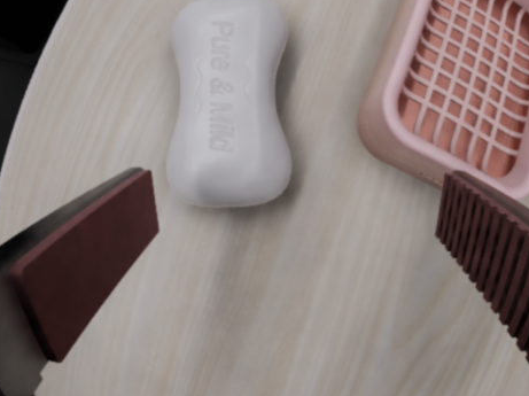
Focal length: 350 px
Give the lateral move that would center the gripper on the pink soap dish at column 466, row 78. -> Right by 8.8 centimetres.
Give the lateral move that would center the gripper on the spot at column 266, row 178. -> Left by 1.1 centimetres.
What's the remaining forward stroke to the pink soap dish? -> About 6.7 centimetres.
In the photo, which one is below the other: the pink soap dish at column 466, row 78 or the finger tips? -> The finger tips.
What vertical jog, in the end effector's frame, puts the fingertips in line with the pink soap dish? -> Up by 4.1 centimetres.
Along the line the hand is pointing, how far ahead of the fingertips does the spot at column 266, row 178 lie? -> About 1.8 centimetres.
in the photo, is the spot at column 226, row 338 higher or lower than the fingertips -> Lower.
